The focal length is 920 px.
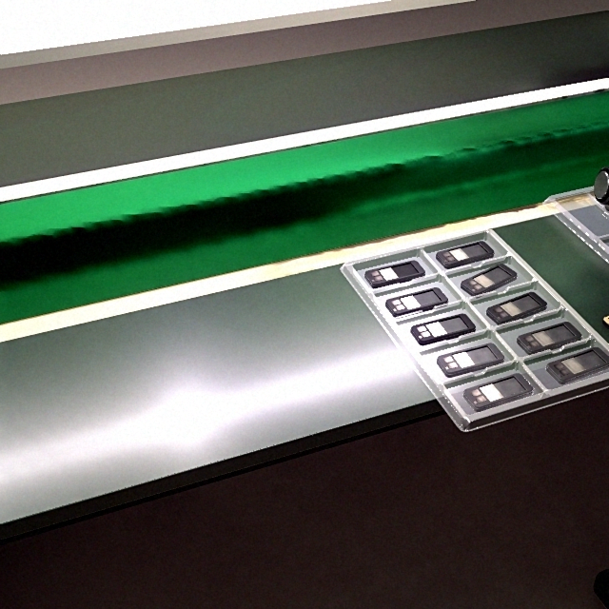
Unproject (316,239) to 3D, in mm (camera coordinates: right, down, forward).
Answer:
(24, -130, 1841)

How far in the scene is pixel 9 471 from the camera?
1.354 m

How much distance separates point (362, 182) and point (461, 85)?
0.557 m

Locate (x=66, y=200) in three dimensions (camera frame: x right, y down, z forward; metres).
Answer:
(-0.503, -0.220, 1.942)

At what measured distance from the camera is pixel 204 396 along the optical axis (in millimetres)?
1482

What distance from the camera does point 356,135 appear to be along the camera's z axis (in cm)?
217.5

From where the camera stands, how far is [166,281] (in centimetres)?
172.7

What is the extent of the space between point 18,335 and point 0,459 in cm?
28.5

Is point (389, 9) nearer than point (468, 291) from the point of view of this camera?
Yes

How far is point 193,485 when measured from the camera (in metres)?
2.260

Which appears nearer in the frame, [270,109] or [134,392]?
[134,392]

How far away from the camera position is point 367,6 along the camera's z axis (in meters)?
1.422

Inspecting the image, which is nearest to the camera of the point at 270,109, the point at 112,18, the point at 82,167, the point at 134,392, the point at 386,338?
the point at 112,18

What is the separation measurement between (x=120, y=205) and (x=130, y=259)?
0.199m

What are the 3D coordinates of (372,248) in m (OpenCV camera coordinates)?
(0.134, -0.109, 1.809)

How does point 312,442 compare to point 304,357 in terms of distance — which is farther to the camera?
point 304,357

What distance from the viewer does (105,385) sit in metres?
1.498

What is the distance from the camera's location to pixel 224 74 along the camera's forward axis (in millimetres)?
2420

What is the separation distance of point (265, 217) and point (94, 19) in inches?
25.13

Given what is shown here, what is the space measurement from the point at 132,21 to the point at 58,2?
14.3 cm

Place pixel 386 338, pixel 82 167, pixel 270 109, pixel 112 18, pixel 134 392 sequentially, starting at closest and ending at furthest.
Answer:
pixel 112 18 → pixel 134 392 → pixel 386 338 → pixel 82 167 → pixel 270 109

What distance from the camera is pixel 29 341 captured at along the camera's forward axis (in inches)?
62.25

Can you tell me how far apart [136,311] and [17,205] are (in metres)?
0.464
